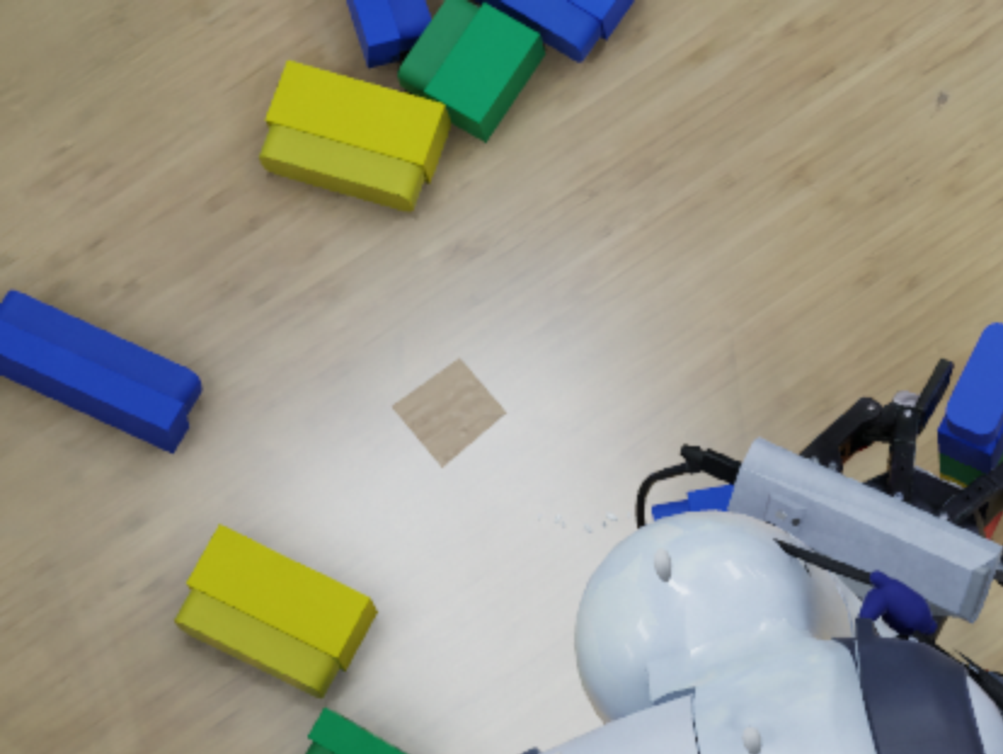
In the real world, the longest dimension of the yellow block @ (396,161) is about 0.10 meters.
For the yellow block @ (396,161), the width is 0.06 meters.
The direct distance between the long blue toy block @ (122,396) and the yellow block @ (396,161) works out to 0.20 meters.
